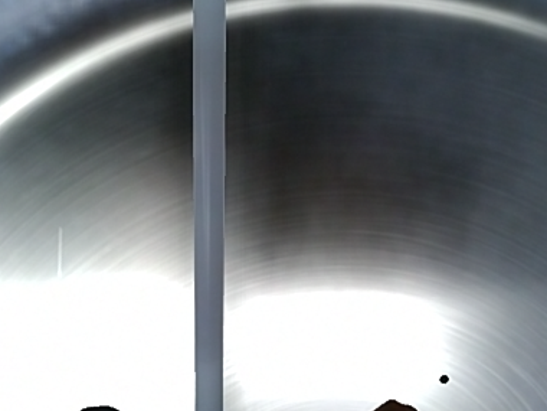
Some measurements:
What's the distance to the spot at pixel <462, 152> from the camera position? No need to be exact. About 15 centimeters
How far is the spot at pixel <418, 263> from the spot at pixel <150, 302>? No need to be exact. About 5 centimeters
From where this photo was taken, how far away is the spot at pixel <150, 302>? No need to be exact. About 16 centimeters
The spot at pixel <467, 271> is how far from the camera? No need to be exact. About 16 centimeters
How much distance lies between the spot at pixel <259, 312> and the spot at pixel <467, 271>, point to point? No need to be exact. About 4 centimeters
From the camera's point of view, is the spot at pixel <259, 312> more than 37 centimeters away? No
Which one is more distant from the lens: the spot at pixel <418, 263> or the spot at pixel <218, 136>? The spot at pixel <418, 263>
